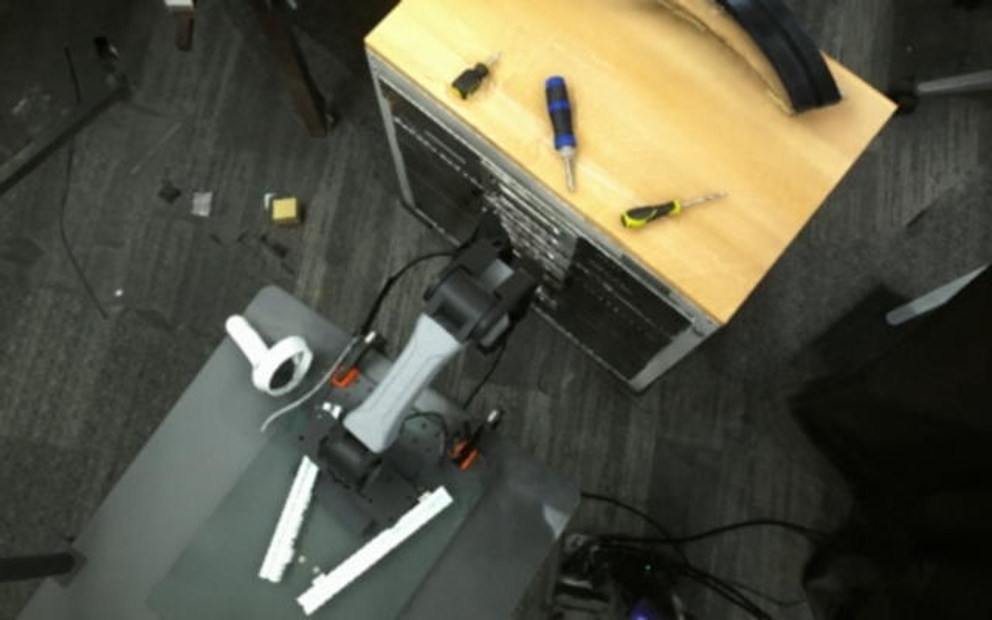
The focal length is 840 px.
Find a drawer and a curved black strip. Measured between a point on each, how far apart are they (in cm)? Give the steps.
Drawer: pixel (478, 158), depth ~ 136.0 cm
Curved black strip: pixel (766, 44), depth ~ 125.3 cm
Difference across the image ~ 45.8 cm
Depth difference = 136.0 - 125.3 = 10.7 cm
Total distance = sqrt(difference across the image**2 + depth difference**2) = sqrt(45.8**2 + 10.7**2) = 47.0 cm
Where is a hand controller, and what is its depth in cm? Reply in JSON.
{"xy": [273, 369], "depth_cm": 122.7}
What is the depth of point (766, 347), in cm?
211.6
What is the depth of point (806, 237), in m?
2.186
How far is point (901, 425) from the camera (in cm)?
151.6
